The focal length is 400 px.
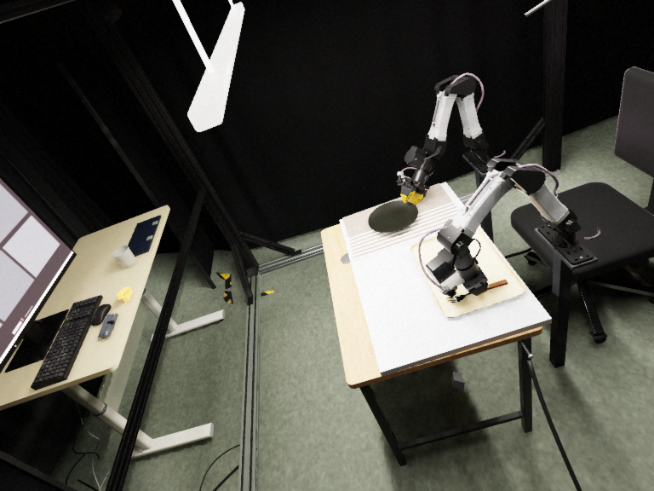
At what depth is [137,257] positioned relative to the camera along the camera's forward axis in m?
2.007

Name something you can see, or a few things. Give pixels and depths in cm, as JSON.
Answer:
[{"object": "black plate", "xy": [399, 212], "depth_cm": 168.2}, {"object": "keyboard", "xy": [80, 312], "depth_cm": 174.0}]

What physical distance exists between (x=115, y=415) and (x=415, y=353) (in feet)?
4.853

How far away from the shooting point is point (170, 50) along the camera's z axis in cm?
222.2

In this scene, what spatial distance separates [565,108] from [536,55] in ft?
1.579

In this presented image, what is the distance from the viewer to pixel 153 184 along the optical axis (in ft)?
8.371

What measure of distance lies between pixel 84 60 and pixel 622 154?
274.5cm

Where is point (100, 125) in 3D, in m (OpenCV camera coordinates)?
(-1.239, -0.656, 2.188)

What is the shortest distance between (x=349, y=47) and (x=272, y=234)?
4.553 ft

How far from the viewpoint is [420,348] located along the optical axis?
1.184 meters

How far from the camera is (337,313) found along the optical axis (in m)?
1.421

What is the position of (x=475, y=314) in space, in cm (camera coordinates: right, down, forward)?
(45.0, 20.8, 121.0)

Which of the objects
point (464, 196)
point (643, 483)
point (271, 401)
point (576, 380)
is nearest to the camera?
point (643, 483)

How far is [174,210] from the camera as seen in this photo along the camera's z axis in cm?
271.5

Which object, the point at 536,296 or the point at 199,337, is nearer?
the point at 536,296

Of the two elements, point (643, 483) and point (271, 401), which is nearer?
point (643, 483)

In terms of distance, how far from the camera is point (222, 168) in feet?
8.782

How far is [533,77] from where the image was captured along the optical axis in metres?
2.582
